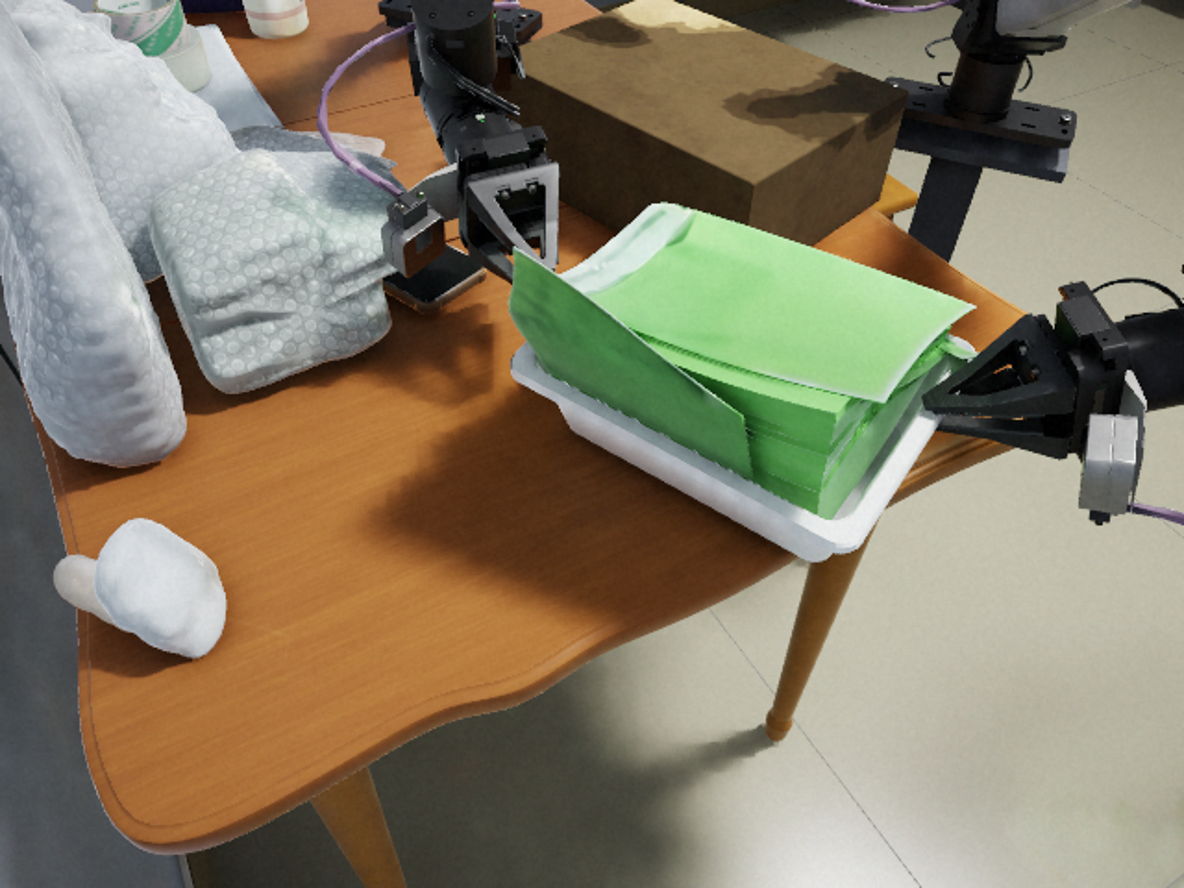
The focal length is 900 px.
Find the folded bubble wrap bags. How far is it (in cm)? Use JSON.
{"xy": [258, 308], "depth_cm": 66.3}
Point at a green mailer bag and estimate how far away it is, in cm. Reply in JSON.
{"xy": [641, 271], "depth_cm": 62.0}
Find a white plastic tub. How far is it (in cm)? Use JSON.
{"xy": [853, 515], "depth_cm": 52.2}
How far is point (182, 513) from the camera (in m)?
0.622
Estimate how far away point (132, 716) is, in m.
0.519
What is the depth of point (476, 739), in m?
1.299
